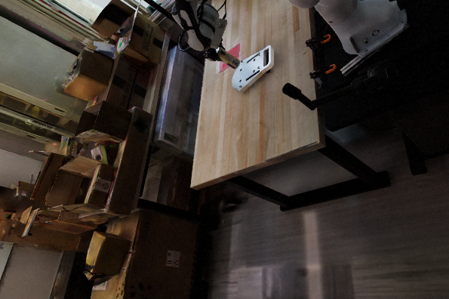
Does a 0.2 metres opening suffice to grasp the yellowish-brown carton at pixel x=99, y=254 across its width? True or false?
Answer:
False
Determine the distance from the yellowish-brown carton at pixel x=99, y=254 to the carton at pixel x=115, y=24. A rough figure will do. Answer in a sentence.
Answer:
It comes to 1.8 metres.
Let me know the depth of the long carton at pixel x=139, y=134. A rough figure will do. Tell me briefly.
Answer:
Depth: 2.1 metres.
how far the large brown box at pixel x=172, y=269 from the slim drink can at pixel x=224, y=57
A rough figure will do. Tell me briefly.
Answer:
Straight line: 1.4 metres.
